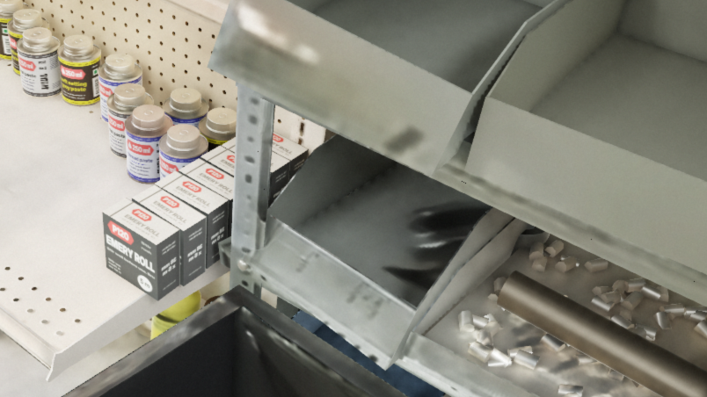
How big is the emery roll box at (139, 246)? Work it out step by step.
Actual size ≈ 10.8 cm
Endpoints: (102, 222), (180, 272)
Apparent size = sqrt((180 - 102)^2 + (272 - 222)^2) = 93 px
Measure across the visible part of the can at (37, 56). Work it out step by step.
Actual size ≈ 11.0 cm
Endpoints: (37, 27), (39, 98)
Apparent size = sqrt((39 - 37)^2 + (98 - 27)^2) = 71 px
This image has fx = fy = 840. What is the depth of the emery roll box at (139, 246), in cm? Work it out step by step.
Distance = focal length * actual size / apparent size = 840 * 10.8 / 93 = 97.5 cm
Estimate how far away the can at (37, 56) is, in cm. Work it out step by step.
Distance = focal length * actual size / apparent size = 840 * 11.0 / 71 = 130.1 cm
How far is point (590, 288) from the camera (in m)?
0.955
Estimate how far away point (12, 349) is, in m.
1.315
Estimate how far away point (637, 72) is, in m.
0.895
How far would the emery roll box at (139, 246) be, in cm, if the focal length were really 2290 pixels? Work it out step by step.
Distance = focal length * actual size / apparent size = 2290 * 10.8 / 93 = 265.9 cm
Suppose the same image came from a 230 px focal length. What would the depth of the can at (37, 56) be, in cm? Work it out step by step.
Distance = focal length * actual size / apparent size = 230 * 11.0 / 71 = 35.6 cm
